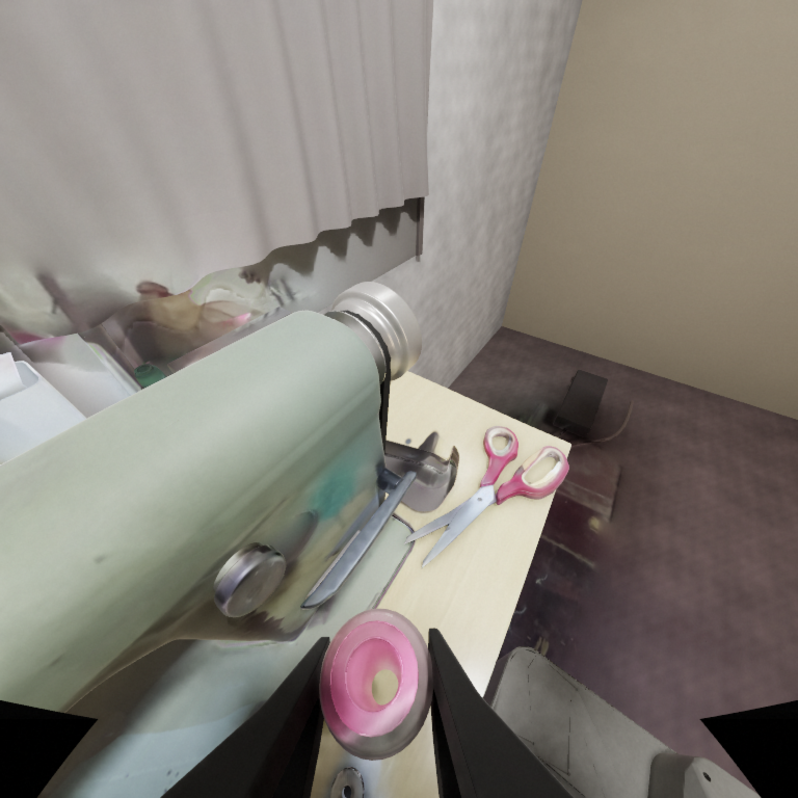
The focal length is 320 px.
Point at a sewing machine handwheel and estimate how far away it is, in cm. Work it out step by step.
Location: (407, 343)
Edge pixels: (349, 288), (411, 367)
Span in the image = √((411 − 349)² + (367 − 288)²) = 100 px
Physical span ≈ 7.8 cm
Depth = focal length × physical span ÷ span in the image = 320 × 7.8 ÷ 100 = 25.0 cm
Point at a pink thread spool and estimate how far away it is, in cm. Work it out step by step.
Location: (339, 675)
Edge pixels: (319, 684), (433, 684)
Span in the image = 433 − 319 = 114 px
Physical span ≈ 3.0 cm
Depth = focal length × physical span ÷ span in the image = 320 × 3.0 ÷ 114 = 8.4 cm
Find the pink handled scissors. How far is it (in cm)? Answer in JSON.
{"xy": [466, 512], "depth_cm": 33.7}
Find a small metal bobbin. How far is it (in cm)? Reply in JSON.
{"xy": [343, 777], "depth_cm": 20.8}
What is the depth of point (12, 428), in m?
0.31
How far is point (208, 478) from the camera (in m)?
0.14
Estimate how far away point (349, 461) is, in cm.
23.1
